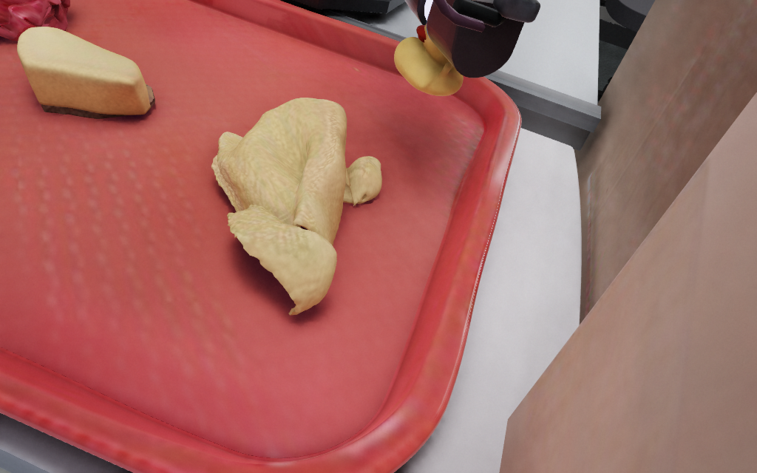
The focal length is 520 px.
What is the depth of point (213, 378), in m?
0.164
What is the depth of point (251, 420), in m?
0.157
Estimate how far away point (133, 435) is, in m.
0.132
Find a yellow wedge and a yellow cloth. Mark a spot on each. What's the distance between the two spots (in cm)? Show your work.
Yellow wedge: at (59, 63), depth ≈ 22.7 cm
Yellow cloth: at (290, 155), depth ≈ 21.5 cm
Gap across the image ≈ 11.0 cm
Depth gap = 22.7 - 21.5 = 1.2 cm
Distance = sqrt(gap across the image^2 + depth gap^2) = sqrt(11.0^2 + 1.2^2) = 11.1 cm
